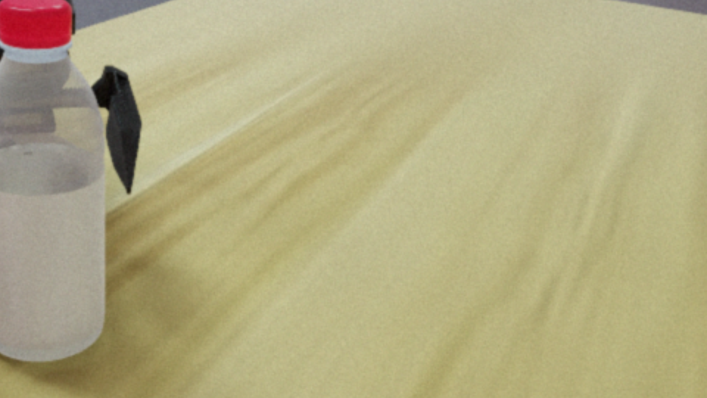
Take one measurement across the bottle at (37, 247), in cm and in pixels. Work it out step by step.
True size ≈ 14.8 cm
Opposite edges: (37, 48), (37, 360)
Apparent size = 360 − 48 = 312 px
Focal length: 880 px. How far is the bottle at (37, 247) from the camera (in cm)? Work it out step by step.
Distance = focal length × true size ÷ apparent size = 880 × 14.8 ÷ 312 = 41.7 cm
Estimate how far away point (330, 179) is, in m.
0.647
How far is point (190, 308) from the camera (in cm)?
47.6
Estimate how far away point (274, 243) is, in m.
0.550
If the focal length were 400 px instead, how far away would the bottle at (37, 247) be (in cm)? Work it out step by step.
Distance = focal length × true size ÷ apparent size = 400 × 14.8 ÷ 312 = 19.0 cm
